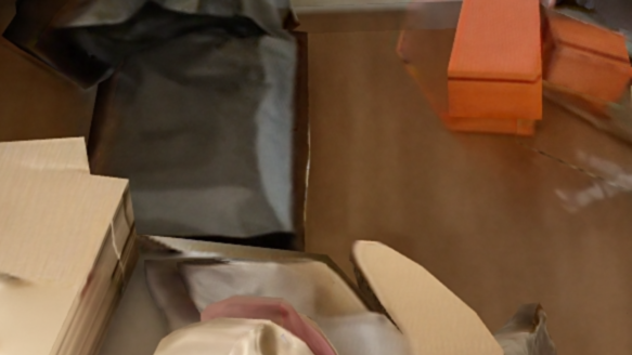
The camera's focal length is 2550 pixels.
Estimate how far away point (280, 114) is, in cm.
338.8
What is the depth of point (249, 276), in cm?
206.1
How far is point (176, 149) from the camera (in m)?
3.350
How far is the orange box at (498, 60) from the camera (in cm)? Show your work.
True span ≈ 11.9 cm
Opposite edges: (449, 60), (540, 60)
Apparent span = 540 − 449 = 91 px
Distance from the camera = focal length × true span ÷ apparent span = 2550 × 11.9 ÷ 91 = 333.5 cm
